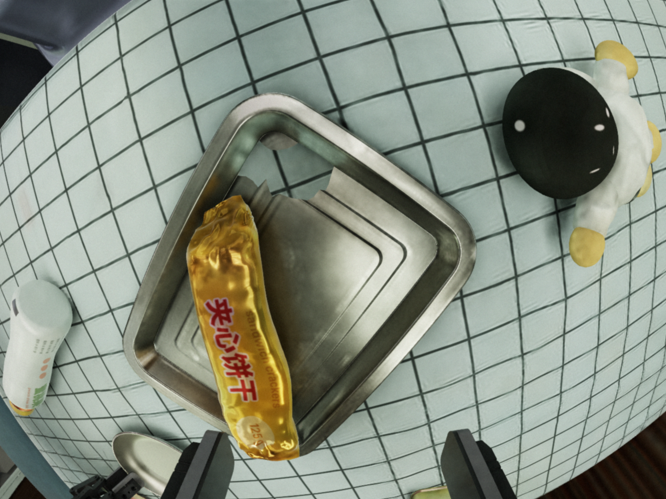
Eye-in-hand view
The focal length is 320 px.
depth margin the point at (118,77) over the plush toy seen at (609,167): 5 cm
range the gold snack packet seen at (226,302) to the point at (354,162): 11 cm
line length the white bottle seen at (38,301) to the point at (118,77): 20 cm
